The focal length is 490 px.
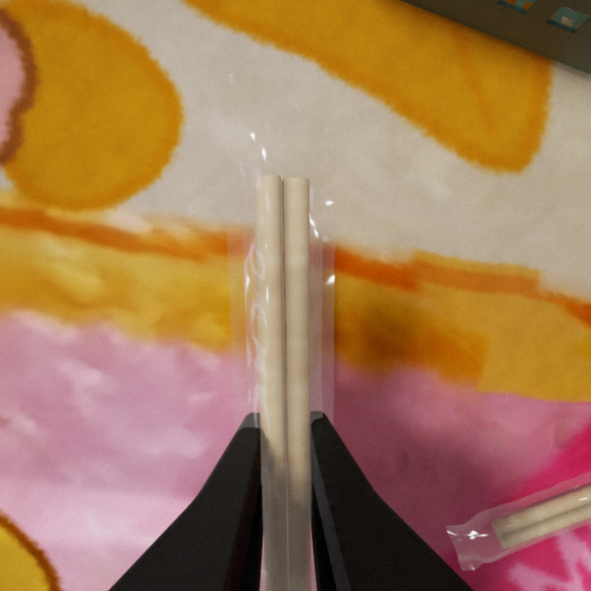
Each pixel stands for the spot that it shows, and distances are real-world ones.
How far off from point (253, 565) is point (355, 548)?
0.123ft

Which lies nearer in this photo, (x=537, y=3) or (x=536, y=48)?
(x=537, y=3)

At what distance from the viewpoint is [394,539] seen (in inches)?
2.45

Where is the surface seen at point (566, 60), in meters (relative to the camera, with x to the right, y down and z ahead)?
(0.085, -0.074, 0.154)

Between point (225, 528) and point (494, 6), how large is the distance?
0.153 meters

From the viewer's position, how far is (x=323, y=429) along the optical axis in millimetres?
95

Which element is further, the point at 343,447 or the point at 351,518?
the point at 343,447

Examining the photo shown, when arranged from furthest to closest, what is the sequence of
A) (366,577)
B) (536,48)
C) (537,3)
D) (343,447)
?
(536,48)
(537,3)
(343,447)
(366,577)

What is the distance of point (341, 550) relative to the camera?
0.198 ft

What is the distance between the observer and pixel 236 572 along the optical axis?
0.207ft

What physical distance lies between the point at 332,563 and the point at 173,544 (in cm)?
2.3

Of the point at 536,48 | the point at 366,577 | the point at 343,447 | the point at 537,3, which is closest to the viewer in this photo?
the point at 366,577

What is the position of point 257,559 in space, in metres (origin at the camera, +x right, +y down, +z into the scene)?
(-0.007, 0.049, 0.091)

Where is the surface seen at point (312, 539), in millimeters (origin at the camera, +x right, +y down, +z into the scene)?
(4, 50, 99)

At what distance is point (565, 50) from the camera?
14.9 centimetres

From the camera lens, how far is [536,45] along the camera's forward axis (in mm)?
152

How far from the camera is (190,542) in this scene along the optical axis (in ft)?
0.204

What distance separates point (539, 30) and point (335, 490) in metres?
0.145

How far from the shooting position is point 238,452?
0.284 ft

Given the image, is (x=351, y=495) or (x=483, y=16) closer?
(x=351, y=495)

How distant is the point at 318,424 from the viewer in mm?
98

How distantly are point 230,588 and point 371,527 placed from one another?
0.064ft
